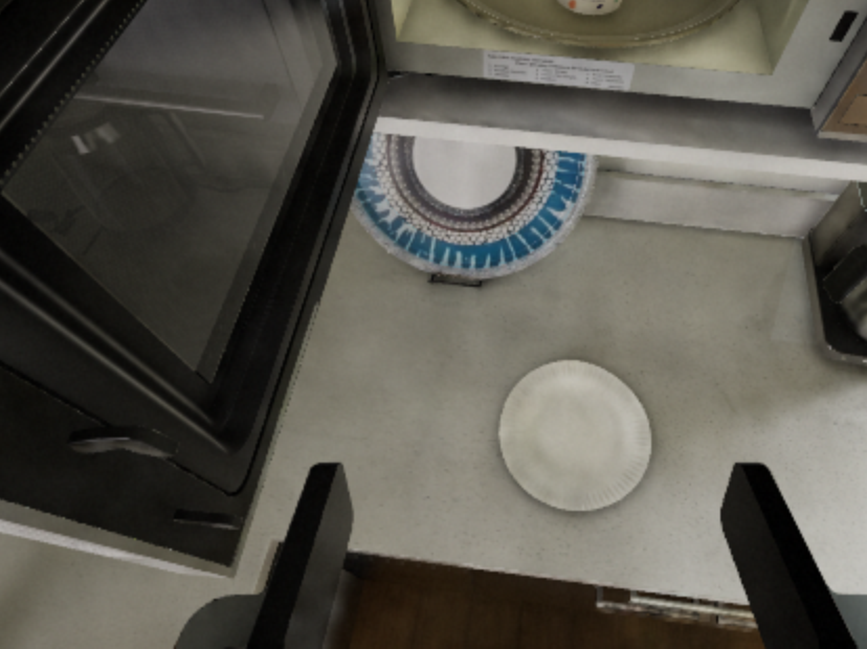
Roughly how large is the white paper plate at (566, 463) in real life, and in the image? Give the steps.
Actual size ≈ 22.5 cm
Edge pixels: (519, 382), (629, 491)
Apparent size = √((629 − 519)² + (491 − 382)²) = 155 px
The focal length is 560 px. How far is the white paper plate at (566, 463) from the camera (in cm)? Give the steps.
Depth = focal length × actual size / apparent size = 560 × 22.5 / 155 = 81.3 cm
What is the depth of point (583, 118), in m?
0.493
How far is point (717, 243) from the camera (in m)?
1.071
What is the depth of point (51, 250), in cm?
17.6
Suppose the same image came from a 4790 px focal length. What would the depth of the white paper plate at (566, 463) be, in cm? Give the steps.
Depth = focal length × actual size / apparent size = 4790 × 22.5 / 155 = 695.3 cm
